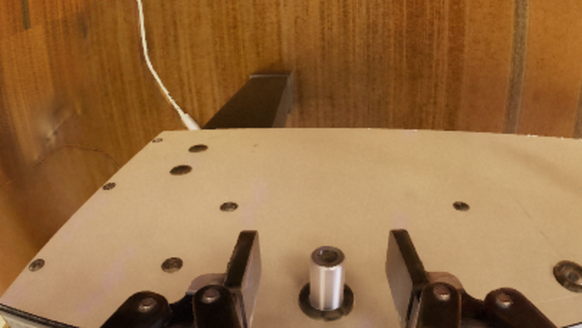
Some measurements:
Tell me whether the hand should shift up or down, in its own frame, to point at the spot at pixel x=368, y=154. down
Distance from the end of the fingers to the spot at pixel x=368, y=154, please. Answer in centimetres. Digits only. 19.2
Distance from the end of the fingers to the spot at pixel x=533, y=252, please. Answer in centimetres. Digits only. 14.4
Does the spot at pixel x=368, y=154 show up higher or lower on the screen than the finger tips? higher
